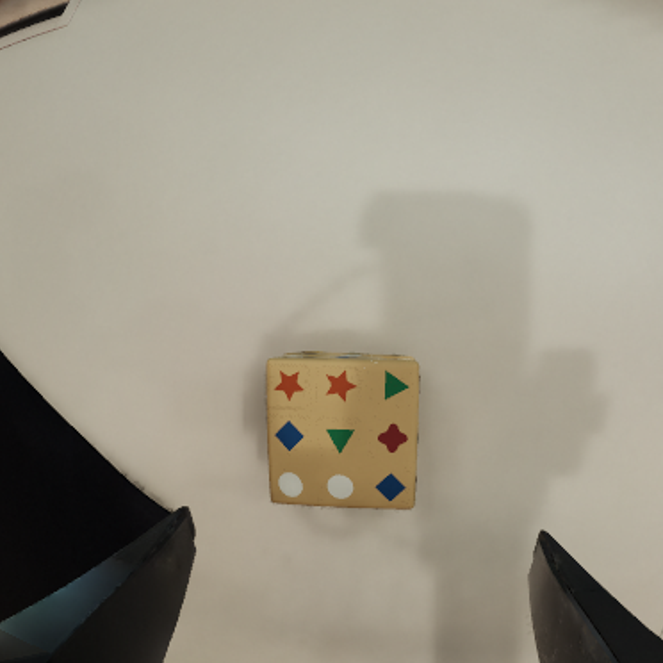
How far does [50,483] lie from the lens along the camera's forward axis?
9.57 inches

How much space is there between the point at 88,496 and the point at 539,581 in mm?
259

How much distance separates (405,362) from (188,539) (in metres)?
0.095

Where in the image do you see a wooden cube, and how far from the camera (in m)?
(330, 409), 0.160 m

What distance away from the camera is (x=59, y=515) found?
9.55 inches

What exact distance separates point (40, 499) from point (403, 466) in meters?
0.256

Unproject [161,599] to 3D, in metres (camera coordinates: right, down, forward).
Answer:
(-0.043, 0.059, 0.084)

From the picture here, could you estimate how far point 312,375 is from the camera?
161 mm

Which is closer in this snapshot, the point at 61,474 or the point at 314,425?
the point at 314,425

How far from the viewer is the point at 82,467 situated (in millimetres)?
238

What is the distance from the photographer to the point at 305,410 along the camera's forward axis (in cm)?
16.1

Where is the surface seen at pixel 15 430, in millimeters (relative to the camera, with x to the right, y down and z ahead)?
(-222, 59, 248)

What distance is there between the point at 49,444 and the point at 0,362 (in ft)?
0.226

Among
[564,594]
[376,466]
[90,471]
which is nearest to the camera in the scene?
[564,594]

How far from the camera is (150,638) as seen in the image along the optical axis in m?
0.078

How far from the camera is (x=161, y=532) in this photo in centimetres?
9.3

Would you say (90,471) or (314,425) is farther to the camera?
(90,471)

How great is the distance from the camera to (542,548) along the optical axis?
84 mm
